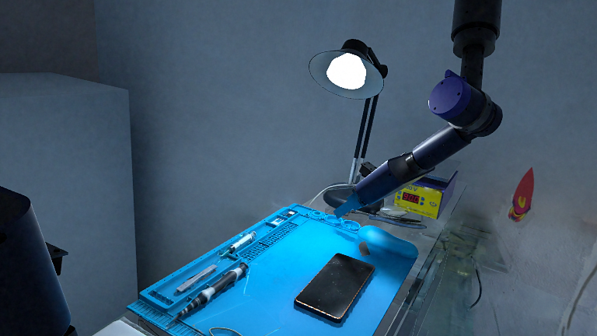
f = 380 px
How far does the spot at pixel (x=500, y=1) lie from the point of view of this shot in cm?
59.9 cm
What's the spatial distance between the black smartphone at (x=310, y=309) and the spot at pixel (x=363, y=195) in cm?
22.6 cm
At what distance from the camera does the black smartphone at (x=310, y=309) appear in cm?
53.5 cm
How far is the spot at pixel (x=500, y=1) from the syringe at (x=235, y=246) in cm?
58.8 cm
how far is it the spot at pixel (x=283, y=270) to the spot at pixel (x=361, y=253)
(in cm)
15.9 cm
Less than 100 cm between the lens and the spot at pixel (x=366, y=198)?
Yes
